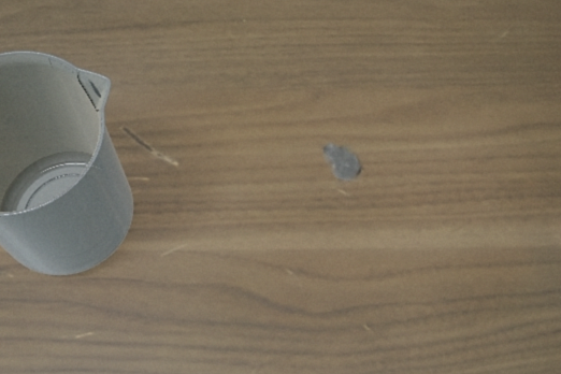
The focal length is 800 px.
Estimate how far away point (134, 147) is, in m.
0.434
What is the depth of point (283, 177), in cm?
42.7
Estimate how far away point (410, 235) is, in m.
0.414
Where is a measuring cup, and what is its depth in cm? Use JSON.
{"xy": [18, 145], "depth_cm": 40.1}
